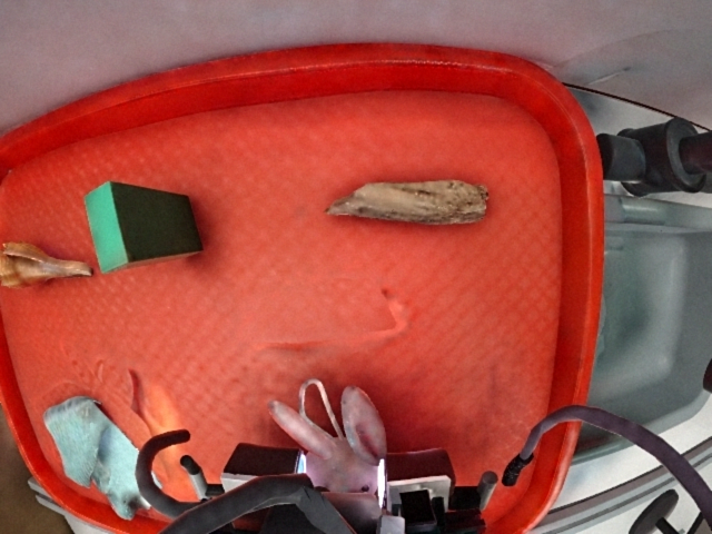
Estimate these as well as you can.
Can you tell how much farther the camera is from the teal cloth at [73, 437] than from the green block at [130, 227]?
52 mm

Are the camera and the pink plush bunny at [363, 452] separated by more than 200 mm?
no

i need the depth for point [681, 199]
159 mm

